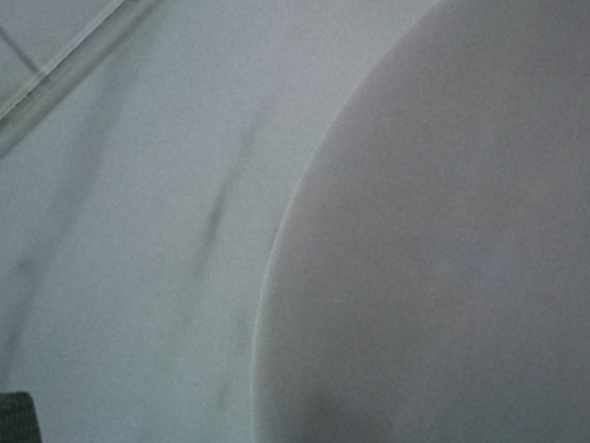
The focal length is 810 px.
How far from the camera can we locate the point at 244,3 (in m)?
0.467

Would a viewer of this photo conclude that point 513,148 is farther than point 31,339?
No

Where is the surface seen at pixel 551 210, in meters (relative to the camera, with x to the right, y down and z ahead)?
(0.017, -0.001, 0.052)

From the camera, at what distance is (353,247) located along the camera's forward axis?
0.066 metres

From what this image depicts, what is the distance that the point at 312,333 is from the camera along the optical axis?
0.068m

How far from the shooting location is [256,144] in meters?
0.424

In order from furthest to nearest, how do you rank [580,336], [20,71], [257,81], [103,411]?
[20,71] → [257,81] → [103,411] → [580,336]

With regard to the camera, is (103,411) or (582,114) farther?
(103,411)

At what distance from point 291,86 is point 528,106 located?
1.255 feet

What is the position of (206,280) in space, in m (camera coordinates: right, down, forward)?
(-0.043, 0.029, 0.397)

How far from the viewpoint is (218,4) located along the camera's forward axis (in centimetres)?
47.1

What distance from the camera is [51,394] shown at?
0.391 meters

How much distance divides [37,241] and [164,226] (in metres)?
0.072

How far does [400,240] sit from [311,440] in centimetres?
1.9

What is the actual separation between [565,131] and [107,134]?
16.39 inches

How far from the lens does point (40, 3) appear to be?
0.474 metres

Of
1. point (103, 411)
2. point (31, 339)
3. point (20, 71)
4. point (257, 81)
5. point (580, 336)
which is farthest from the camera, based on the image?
point (20, 71)

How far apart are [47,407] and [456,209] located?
36.6cm

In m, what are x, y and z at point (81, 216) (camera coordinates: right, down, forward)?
(-0.114, -0.003, 0.431)

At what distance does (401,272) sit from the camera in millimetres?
60

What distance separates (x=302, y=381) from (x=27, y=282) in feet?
1.245

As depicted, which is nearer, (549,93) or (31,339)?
(549,93)

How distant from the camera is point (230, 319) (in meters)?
0.385
